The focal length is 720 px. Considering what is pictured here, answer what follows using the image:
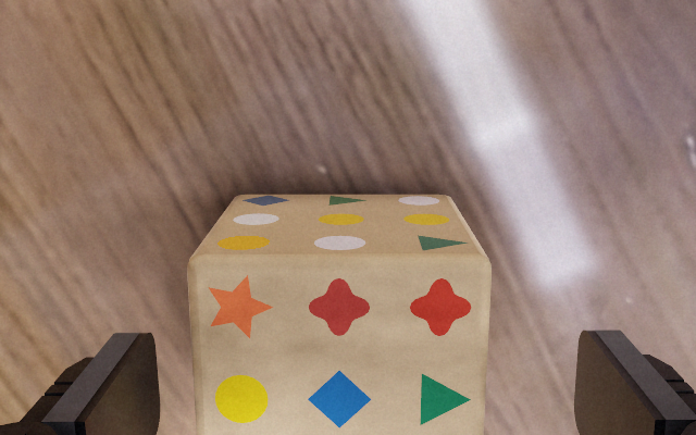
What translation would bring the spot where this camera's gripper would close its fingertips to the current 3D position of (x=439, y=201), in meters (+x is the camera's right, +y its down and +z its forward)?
(0.019, -0.034, 0.027)

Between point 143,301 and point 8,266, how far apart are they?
0.037 meters

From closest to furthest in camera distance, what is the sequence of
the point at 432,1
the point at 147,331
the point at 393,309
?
the point at 393,309 → the point at 432,1 → the point at 147,331

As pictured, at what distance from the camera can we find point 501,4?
17.7 cm

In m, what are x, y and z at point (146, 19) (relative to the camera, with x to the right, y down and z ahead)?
(-0.050, -0.049, 0.179)

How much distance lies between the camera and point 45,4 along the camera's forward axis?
178mm

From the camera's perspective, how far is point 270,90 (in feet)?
0.599

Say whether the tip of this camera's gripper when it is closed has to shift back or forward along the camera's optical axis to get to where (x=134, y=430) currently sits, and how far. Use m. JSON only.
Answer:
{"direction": "back", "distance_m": 0.020}

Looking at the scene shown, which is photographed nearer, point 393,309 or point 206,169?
point 393,309

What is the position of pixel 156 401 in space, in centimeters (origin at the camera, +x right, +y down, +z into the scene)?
(-3.9, 3.7, 14.5)

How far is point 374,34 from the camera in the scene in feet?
0.588

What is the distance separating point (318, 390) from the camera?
0.139 metres

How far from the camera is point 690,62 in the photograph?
0.592 ft

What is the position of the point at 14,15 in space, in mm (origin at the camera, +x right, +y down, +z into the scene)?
(-83, -50, 179)

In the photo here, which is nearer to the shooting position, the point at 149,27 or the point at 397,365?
the point at 397,365

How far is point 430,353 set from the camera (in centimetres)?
13.7

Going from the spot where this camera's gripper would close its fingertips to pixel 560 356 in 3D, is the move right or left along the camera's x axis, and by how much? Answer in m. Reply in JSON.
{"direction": "right", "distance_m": 0.055}

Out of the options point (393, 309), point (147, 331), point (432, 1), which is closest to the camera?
point (393, 309)

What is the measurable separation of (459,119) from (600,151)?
1.49 inches

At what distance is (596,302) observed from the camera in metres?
0.196

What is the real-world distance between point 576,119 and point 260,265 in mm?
96

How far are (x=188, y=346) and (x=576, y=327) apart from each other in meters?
0.107

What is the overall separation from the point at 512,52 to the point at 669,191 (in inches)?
2.19

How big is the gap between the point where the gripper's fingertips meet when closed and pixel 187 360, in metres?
0.070

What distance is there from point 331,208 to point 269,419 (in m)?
0.053

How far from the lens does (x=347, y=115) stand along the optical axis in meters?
0.184
